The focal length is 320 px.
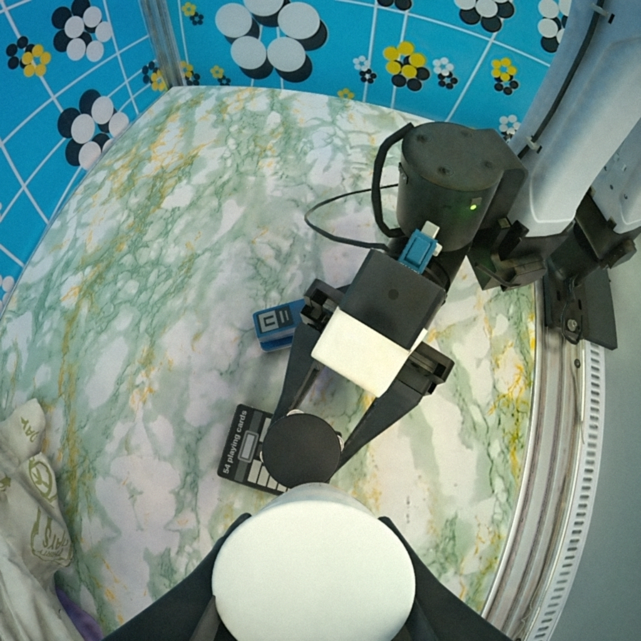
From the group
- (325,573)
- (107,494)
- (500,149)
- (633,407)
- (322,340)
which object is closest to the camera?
(325,573)

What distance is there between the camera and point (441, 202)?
148 mm

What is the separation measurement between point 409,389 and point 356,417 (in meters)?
0.127

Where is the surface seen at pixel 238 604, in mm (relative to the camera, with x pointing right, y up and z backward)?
(-16, -54, -43)

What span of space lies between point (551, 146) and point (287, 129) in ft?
1.338

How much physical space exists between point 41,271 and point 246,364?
1.146 ft

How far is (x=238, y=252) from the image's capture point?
13.82 inches

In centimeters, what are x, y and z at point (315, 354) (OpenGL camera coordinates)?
(-0.2, -1.2, -11.7)

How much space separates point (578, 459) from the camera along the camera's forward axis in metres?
0.268

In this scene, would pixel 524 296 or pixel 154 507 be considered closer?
pixel 154 507

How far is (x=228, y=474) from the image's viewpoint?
25.0 cm

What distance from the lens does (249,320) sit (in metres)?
0.322

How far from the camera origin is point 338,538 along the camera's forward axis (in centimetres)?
5.0

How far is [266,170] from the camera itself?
0.402m

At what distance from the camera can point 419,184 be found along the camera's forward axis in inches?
5.79

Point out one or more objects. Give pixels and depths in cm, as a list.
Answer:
- patterned cloth (28, 504): 19.1 cm

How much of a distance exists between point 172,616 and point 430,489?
0.283m

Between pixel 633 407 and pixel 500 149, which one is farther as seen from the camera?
pixel 633 407
